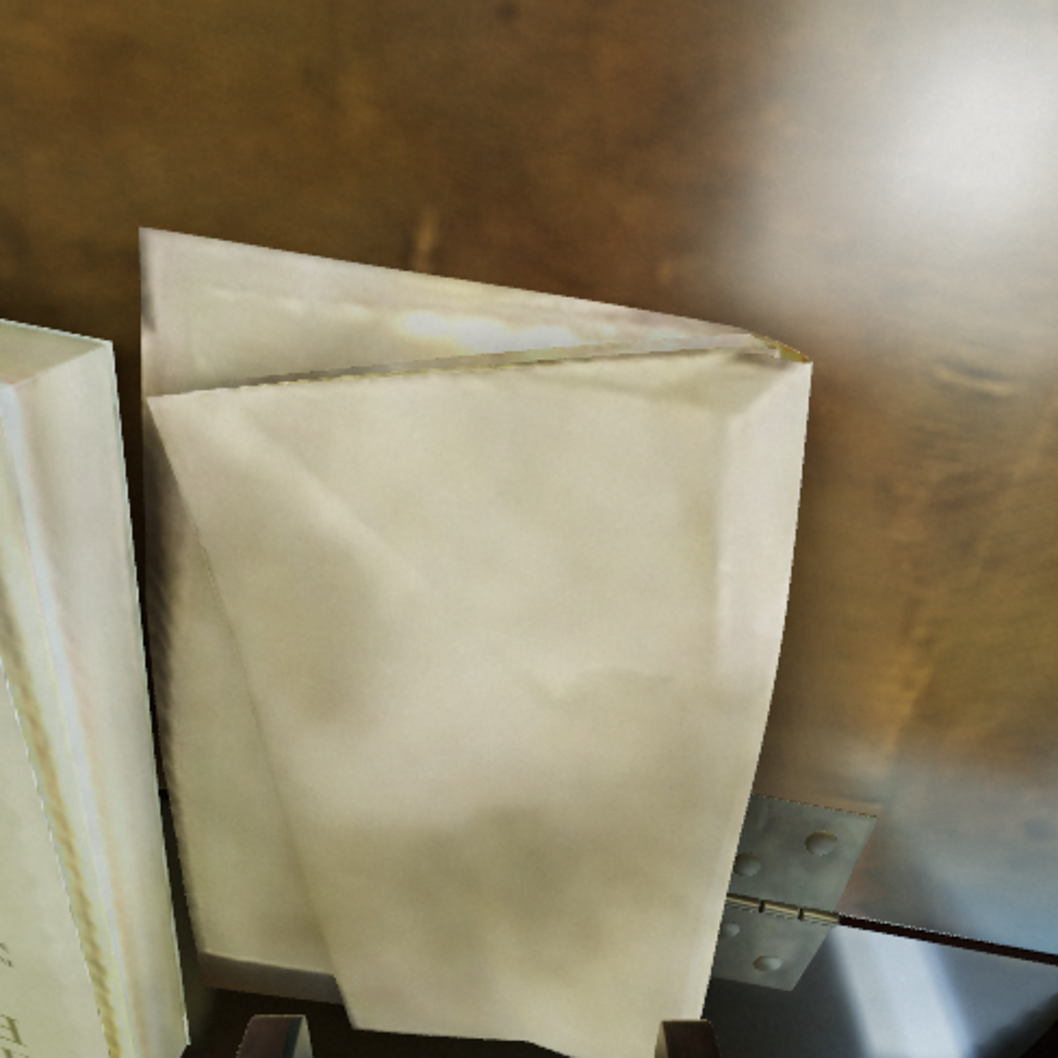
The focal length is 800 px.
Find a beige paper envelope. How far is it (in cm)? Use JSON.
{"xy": [471, 499], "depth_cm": 12.1}
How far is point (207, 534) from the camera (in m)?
0.135
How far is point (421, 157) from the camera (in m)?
0.117
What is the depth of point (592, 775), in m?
0.152
